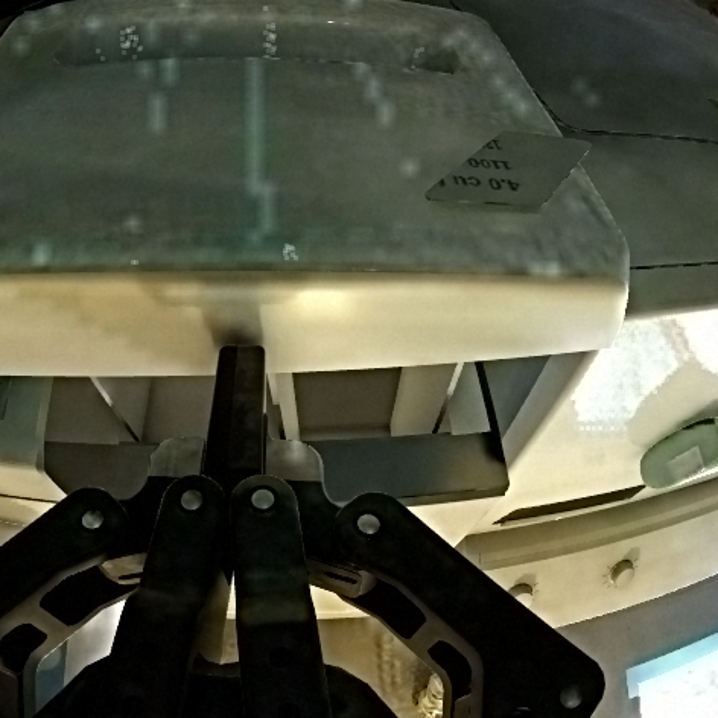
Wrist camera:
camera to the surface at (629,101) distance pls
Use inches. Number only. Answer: 17.0
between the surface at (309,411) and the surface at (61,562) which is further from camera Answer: surface at (309,411)
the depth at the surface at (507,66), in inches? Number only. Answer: 6.7
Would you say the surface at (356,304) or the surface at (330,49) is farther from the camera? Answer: surface at (330,49)
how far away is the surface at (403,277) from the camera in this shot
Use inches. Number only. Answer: 4.3
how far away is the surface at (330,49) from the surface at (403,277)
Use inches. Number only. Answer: 4.6
